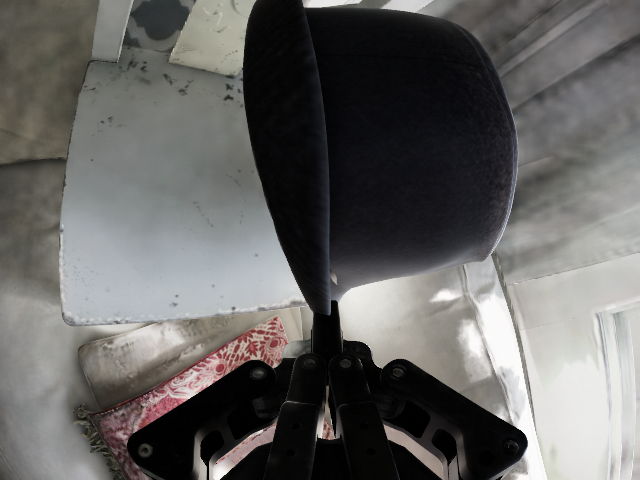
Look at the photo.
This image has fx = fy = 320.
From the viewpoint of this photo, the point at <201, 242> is 29 cm away.
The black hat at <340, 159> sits 10 cm from the camera.
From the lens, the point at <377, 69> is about 9 cm away.
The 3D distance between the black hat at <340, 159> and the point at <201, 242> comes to 23 cm.
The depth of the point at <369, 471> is 7 cm.
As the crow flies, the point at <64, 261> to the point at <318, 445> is 25 cm.
